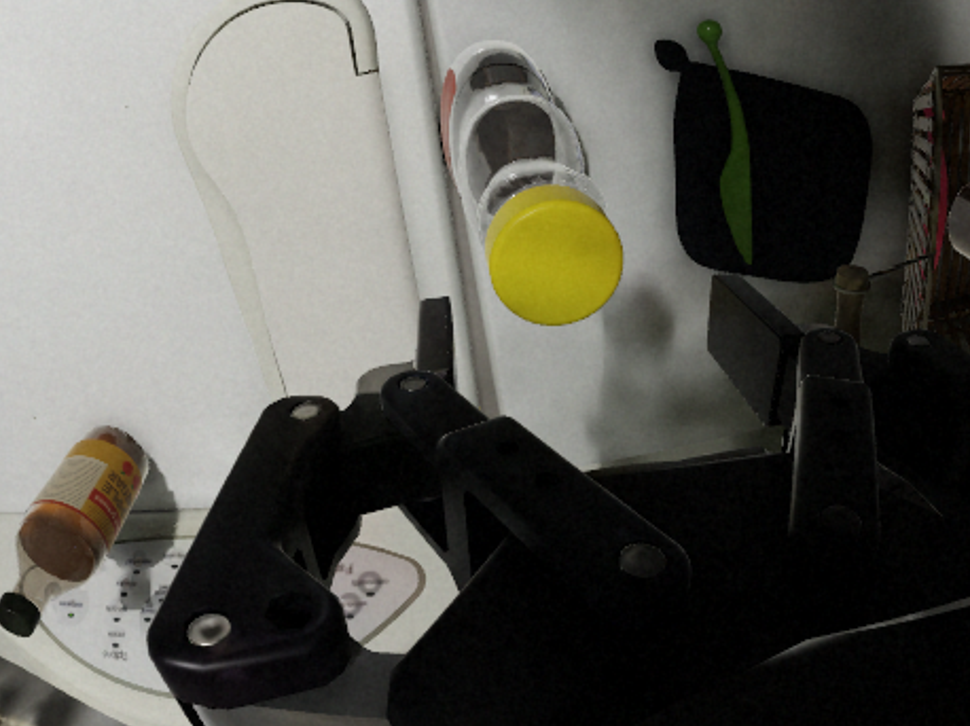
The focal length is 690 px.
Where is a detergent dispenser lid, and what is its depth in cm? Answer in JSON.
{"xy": [272, 79], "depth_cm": 39.4}
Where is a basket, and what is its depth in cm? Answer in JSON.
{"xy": [962, 85], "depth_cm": 38.5}
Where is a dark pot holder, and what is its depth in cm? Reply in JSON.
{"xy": [822, 204], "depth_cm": 43.1}
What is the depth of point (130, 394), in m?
0.488
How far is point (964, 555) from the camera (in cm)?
6.7
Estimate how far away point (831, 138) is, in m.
0.421
